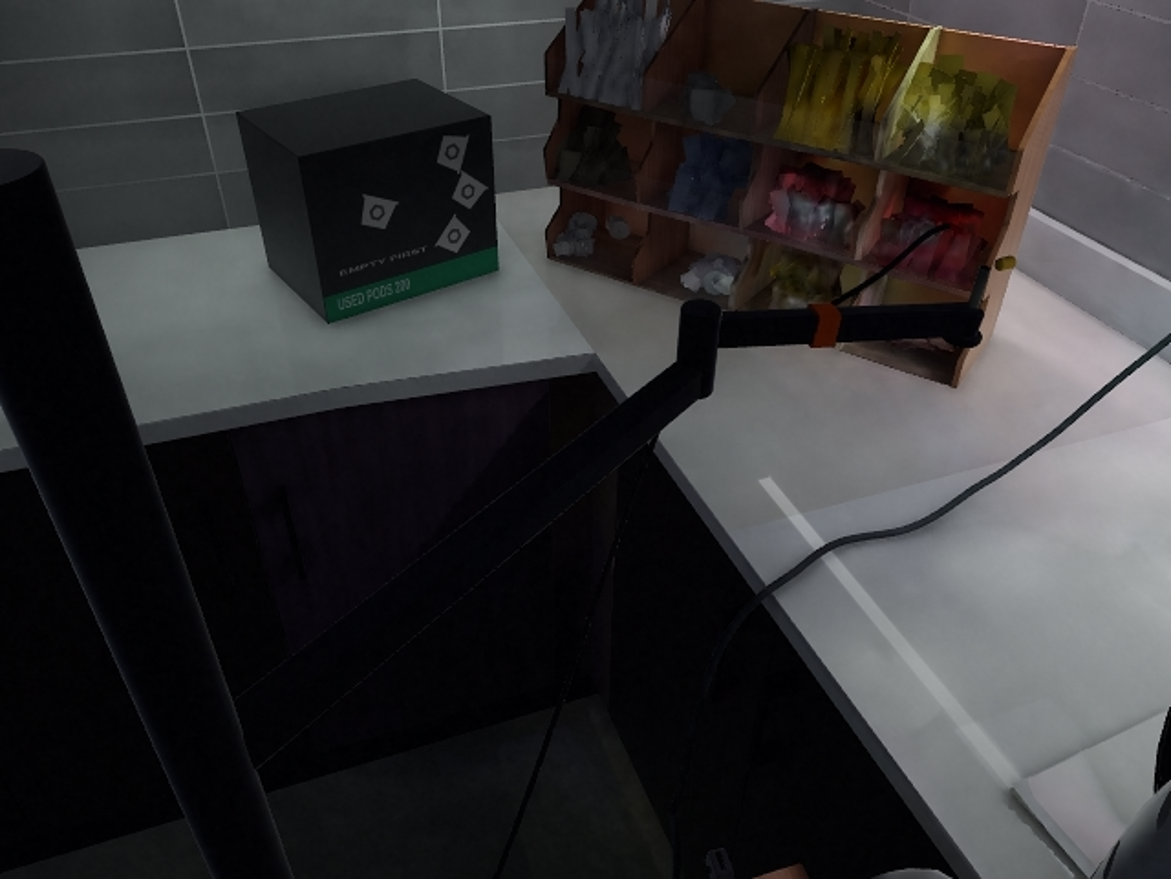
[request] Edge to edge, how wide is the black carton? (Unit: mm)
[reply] 370 mm
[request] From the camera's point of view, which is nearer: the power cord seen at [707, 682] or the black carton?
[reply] the power cord
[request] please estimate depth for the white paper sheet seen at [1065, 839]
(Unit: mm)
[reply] 730 mm
